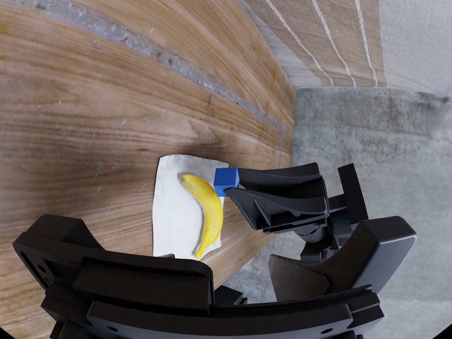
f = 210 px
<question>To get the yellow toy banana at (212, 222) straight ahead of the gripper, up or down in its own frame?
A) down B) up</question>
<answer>A)</answer>
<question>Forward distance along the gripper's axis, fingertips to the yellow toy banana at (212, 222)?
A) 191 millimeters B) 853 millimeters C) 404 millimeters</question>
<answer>A)</answer>
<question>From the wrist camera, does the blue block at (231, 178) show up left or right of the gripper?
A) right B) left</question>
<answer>A)</answer>
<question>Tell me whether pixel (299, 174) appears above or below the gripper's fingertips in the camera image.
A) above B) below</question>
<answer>A)</answer>
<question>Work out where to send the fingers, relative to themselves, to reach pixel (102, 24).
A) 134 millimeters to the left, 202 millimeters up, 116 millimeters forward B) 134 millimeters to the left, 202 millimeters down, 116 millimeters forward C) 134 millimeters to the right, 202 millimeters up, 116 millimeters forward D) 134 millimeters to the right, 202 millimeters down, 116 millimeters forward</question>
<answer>A)</answer>
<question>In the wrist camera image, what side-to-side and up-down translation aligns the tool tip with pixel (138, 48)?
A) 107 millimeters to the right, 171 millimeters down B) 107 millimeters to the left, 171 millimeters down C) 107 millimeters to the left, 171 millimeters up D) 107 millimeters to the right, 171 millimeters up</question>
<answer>C)</answer>
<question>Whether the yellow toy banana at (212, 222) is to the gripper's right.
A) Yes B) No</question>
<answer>B)</answer>
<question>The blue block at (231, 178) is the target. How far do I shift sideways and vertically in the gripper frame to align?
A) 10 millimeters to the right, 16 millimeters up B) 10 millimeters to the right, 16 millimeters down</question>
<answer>A)</answer>
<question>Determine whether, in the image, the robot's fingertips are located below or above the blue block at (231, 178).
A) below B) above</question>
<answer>A)</answer>
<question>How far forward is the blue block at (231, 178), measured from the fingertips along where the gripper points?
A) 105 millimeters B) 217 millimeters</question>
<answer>A)</answer>
